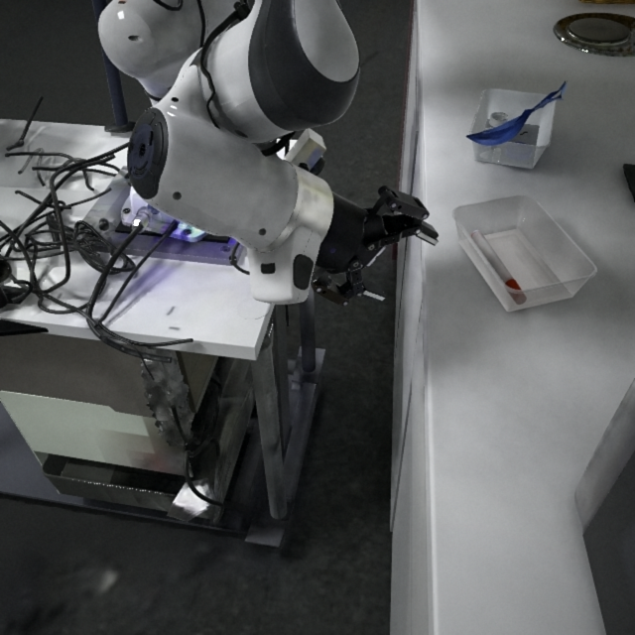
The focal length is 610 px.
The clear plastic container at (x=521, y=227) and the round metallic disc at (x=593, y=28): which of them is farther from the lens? The round metallic disc
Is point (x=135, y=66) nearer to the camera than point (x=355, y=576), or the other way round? Point (x=135, y=66)
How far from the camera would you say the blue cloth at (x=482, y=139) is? 0.900 meters
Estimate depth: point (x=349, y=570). 1.416 meters
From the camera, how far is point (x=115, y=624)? 1.347 meters
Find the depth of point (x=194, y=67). 0.516 meters
